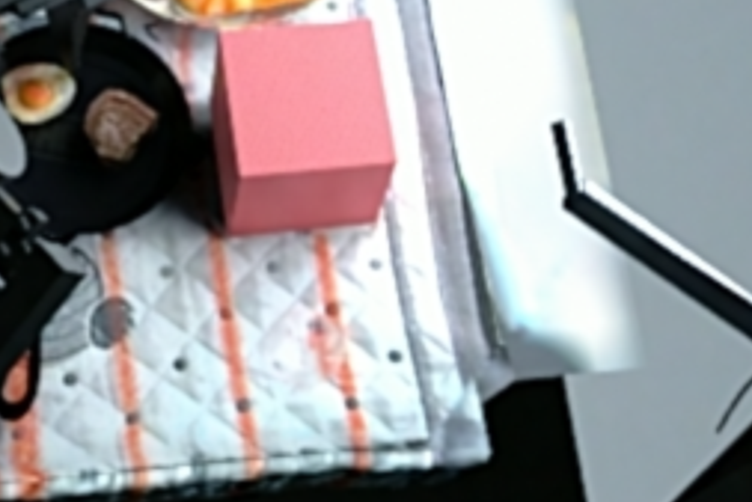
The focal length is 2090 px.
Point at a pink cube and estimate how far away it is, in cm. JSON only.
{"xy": [310, 170], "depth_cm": 126.6}
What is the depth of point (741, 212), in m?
1.169
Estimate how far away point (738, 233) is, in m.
1.176
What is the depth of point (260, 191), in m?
1.286
